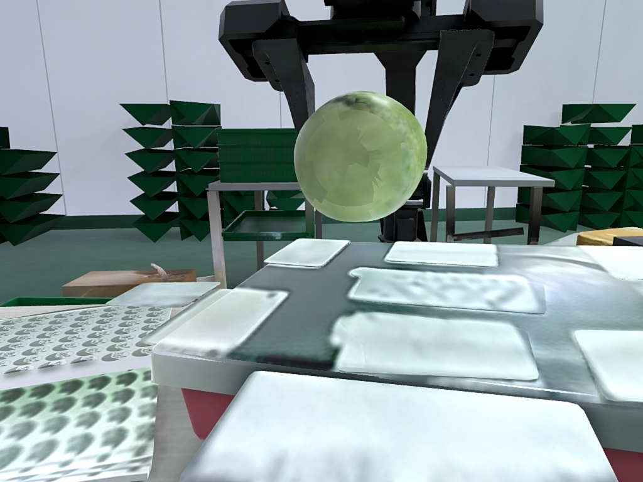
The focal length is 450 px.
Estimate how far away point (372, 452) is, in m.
0.137
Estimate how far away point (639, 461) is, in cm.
17.7
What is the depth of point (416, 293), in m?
0.264
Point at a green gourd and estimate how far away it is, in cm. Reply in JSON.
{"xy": [378, 138], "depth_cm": 19.4}
